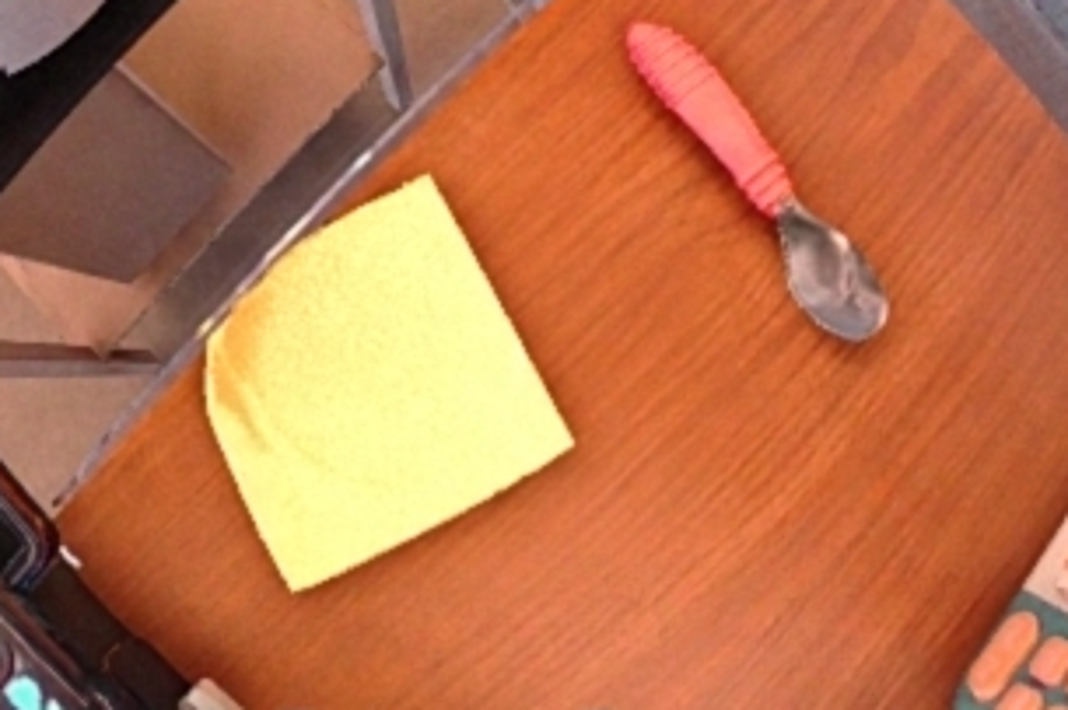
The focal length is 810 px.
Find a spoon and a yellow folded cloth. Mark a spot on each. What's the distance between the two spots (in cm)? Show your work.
Spoon: at (824, 260), depth ≈ 26.6 cm
Yellow folded cloth: at (407, 389), depth ≈ 26.2 cm
Difference across the image ≈ 15.3 cm
Depth difference = 26.6 − 26.2 = 0.4 cm
Straight-line distance = √(difference across the image² + depth difference²) = √(15.3² + 0.4²) = 15.3 cm
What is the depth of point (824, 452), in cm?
26.3
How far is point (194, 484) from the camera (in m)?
0.269
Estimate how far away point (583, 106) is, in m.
0.273
